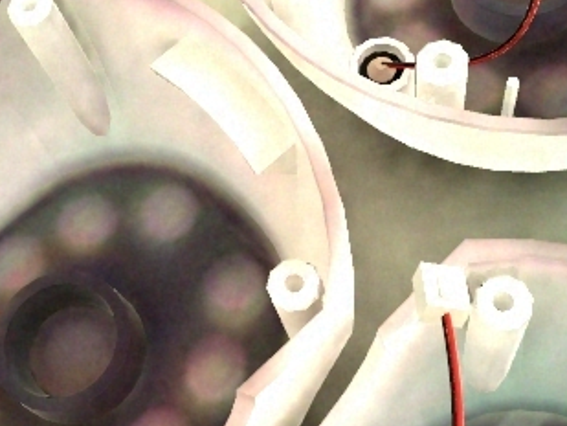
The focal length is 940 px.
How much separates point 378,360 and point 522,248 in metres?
0.017

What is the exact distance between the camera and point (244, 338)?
12.7cm

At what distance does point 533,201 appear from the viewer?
13.5 cm

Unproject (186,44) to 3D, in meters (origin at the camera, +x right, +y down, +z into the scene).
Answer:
(-0.012, -0.020, 0.113)

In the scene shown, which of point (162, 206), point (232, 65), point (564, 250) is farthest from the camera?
point (162, 206)

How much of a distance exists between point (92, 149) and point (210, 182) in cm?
1.8

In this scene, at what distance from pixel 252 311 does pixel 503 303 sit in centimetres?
4.3

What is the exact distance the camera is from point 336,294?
9.1 cm

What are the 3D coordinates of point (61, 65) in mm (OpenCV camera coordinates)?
(-28, -19, 120)

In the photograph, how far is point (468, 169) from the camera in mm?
138

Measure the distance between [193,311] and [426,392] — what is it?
34mm

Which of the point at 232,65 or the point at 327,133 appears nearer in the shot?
the point at 232,65

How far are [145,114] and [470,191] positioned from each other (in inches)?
1.88

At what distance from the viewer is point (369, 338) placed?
130 millimetres

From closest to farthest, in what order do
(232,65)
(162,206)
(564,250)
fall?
(564,250) → (232,65) → (162,206)

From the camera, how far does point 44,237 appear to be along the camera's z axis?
0.137 m

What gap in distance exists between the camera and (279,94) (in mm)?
100

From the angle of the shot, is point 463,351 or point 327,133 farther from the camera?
point 327,133

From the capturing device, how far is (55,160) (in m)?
0.139

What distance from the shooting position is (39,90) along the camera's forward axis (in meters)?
0.130

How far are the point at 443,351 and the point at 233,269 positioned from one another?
1.39 inches

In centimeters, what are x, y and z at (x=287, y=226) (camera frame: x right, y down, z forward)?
(0.0, 0.2, 12.5)
